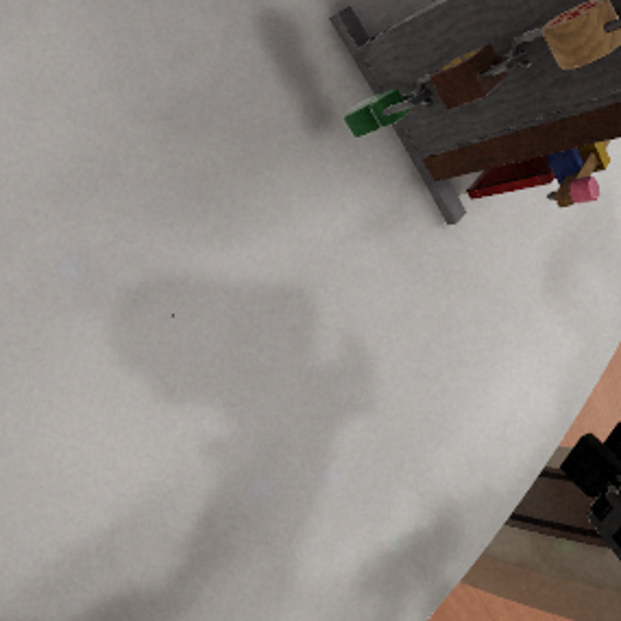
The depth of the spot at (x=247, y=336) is 30.4 cm.
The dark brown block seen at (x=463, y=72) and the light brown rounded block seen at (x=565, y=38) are 5.3 cm apart.
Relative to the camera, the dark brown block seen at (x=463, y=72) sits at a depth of 23.1 cm.
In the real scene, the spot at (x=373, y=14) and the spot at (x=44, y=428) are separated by 31.9 cm, point to point.
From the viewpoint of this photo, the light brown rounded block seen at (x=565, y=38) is 18.6 cm away.
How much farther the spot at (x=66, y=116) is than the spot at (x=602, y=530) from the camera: 6.3 cm.
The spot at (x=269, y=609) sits 31.1 cm from the camera.
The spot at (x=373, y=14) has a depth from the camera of 35.7 cm.
